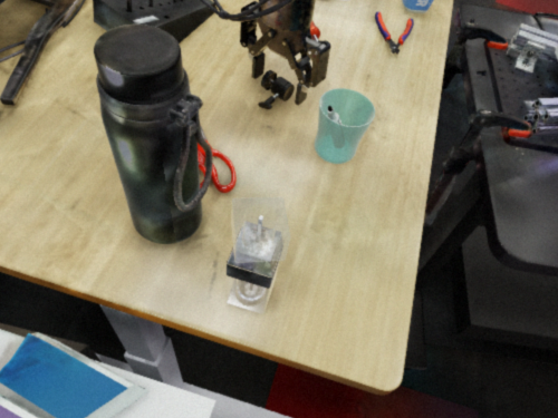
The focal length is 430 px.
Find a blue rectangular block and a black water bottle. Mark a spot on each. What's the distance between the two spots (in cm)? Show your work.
Blue rectangular block: pixel (105, 396), depth ~ 42.1 cm
Black water bottle: pixel (166, 202), depth ~ 44.5 cm
Difference in the image plane ~ 20.2 cm
Depth difference = 44.5 - 42.1 = 2.4 cm
Straight-line distance = sqrt(difference in the image plane**2 + depth difference**2) = sqrt(20.2**2 + 2.4**2) = 20.3 cm
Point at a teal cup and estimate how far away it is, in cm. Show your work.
Location: (354, 105)
Opposite edges: (322, 158), (355, 91)
Apparent size = sqrt((355 - 322)**2 + (158 - 91)**2) = 75 px
Physical size ~ 10.1 cm
Distance = focal length * physical size / apparent size = 430 * 10.1 / 75 = 57.9 cm
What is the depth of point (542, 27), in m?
0.939
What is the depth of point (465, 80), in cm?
83.8
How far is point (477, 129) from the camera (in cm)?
73.0
